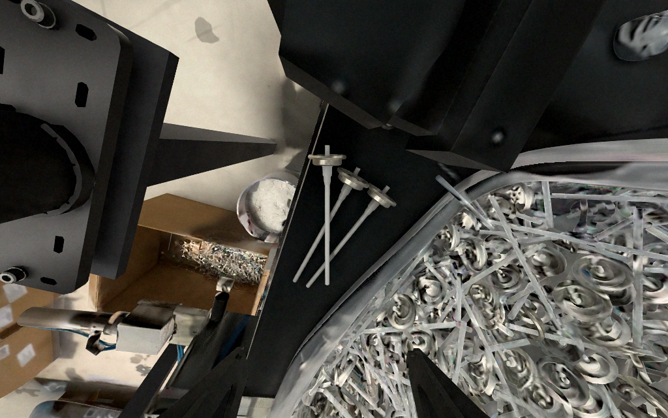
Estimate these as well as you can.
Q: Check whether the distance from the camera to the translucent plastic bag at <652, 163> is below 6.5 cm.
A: no
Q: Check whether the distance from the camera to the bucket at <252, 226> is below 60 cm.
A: no
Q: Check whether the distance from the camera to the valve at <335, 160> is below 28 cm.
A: yes
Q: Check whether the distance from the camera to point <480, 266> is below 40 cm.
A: yes
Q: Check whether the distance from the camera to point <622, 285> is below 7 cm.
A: no
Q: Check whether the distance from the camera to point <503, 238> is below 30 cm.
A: yes
